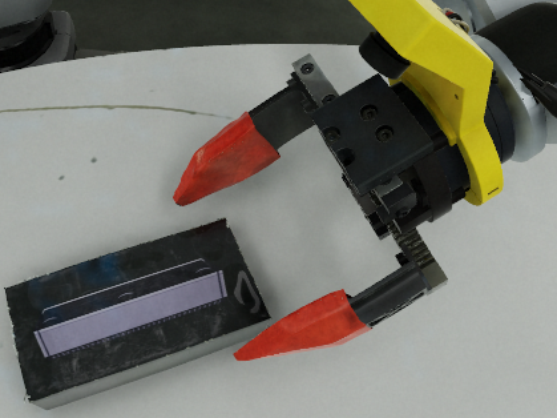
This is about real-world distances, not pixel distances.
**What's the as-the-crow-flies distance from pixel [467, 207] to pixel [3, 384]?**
approximately 29.4 cm

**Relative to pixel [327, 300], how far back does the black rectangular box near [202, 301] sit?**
approximately 3.7 cm

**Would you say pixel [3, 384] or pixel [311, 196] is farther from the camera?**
pixel [311, 196]

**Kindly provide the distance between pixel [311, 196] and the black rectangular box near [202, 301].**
approximately 10.2 cm

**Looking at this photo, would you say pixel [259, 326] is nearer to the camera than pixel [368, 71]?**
yes

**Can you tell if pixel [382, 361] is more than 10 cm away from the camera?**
yes

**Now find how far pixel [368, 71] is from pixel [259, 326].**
approximately 23.9 cm

